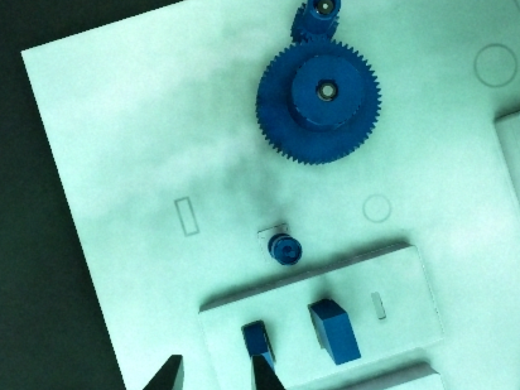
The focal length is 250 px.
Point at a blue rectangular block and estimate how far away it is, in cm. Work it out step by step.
Location: (326, 323)
Edge pixels: (320, 337), (351, 326)
Apparent size = sqrt((351 - 320)^2 + (337 - 326)^2) = 33 px
Real size: about 1.5 cm
Distance = focal length * real size / apparent size = 250 * 1.5 / 33 = 11.4 cm
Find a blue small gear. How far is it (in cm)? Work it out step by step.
Location: (323, 25)
Edge pixels: (295, 15), (336, 15)
Apparent size = 336 - 295 = 41 px
Real size: about 2.1 cm
Distance = focal length * real size / apparent size = 250 * 2.1 / 41 = 12.8 cm
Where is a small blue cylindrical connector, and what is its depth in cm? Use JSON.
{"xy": [284, 254], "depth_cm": 11.1}
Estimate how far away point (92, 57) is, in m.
0.136
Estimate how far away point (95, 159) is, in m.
0.136
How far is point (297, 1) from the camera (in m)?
0.137
